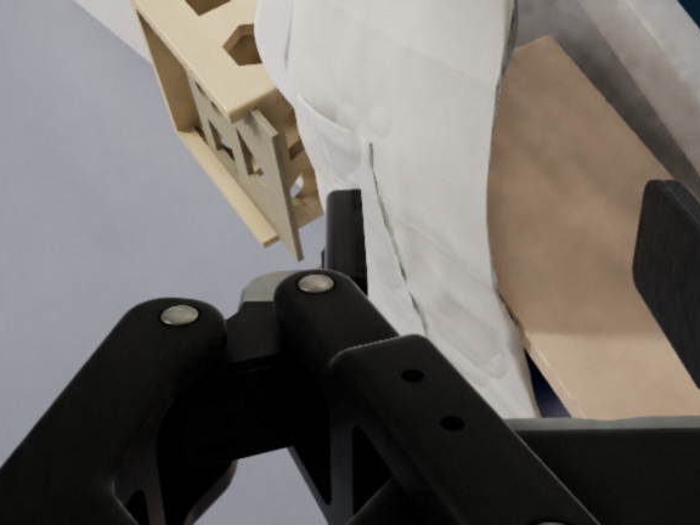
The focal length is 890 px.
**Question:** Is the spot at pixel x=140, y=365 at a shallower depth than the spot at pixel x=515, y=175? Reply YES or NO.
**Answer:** YES

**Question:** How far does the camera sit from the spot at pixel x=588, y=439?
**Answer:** 0.098 m

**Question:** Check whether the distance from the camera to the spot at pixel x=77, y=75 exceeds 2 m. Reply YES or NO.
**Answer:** NO

